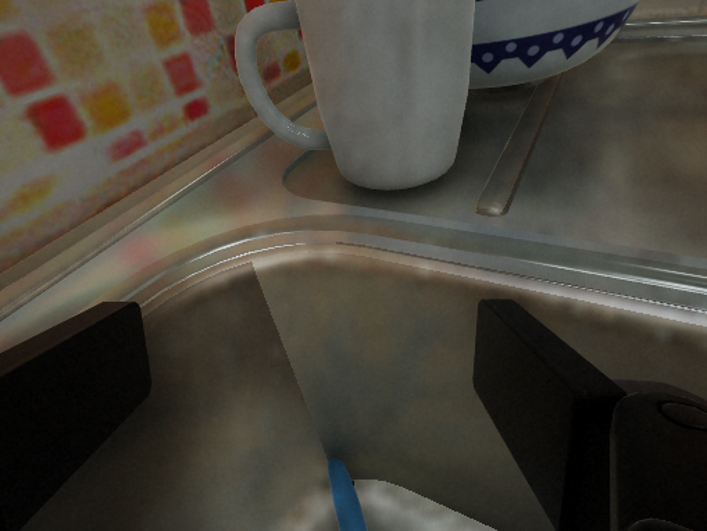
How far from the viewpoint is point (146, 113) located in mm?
206

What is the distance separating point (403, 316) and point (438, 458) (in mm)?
94

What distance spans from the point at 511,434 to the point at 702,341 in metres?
0.07

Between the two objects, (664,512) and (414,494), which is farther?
(414,494)

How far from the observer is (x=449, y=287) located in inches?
4.90

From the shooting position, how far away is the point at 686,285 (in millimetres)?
103

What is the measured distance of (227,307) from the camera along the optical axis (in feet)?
0.47

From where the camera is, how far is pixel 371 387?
0.585 feet

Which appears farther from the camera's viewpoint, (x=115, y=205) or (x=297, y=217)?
(x=115, y=205)

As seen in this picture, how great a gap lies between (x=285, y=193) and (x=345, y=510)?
15.5cm

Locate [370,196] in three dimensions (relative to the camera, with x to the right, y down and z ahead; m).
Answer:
(0.007, -0.030, 0.170)

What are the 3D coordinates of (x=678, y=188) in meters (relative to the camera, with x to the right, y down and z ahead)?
(0.121, -0.029, 0.144)

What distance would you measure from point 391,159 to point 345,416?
128 millimetres

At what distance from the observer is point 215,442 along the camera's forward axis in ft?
0.53

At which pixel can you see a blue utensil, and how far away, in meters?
[350,519], 0.186 meters

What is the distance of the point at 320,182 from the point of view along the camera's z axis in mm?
186

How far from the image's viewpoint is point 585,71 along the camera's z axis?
253 mm

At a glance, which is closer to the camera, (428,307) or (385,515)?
(428,307)
